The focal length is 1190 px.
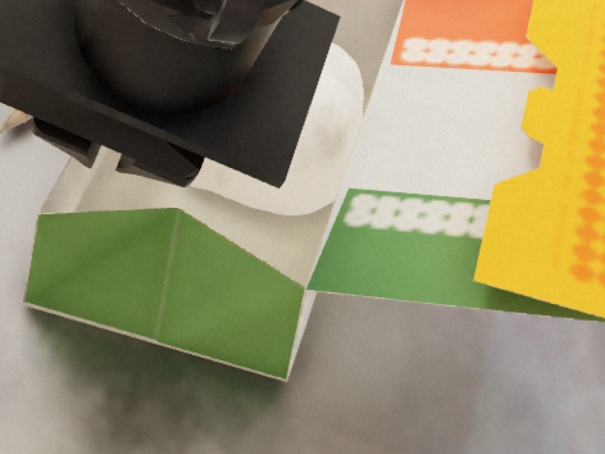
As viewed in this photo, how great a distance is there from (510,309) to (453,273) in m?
0.024

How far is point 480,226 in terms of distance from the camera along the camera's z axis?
0.407m

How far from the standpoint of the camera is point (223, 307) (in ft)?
1.377

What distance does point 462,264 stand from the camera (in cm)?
39.5

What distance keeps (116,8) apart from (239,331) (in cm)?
14.0

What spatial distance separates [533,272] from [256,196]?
0.467ft

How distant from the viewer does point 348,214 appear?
419 millimetres

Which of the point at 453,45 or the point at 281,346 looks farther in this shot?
the point at 453,45

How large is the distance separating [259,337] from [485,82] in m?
0.134

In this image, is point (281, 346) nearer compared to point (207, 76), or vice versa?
point (207, 76)

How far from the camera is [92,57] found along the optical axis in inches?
13.97

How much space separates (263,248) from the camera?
1.568ft

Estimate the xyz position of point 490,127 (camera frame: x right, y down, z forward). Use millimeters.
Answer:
(70, -37, 442)

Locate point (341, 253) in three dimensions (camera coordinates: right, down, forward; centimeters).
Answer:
(1.3, 0.9, 40.6)

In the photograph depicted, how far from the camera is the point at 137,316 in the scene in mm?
440

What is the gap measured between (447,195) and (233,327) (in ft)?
0.291

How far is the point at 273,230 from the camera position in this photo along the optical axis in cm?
48.5

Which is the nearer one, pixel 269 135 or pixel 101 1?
pixel 101 1

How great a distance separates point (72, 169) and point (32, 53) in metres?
0.086

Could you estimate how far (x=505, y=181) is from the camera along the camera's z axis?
1.322 feet

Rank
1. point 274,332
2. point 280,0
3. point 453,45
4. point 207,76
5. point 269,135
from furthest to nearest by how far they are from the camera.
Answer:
point 453,45
point 274,332
point 269,135
point 207,76
point 280,0

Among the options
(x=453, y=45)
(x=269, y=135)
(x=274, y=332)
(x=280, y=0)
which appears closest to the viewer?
(x=280, y=0)

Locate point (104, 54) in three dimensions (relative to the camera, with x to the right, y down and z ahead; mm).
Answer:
(-58, -50, 348)
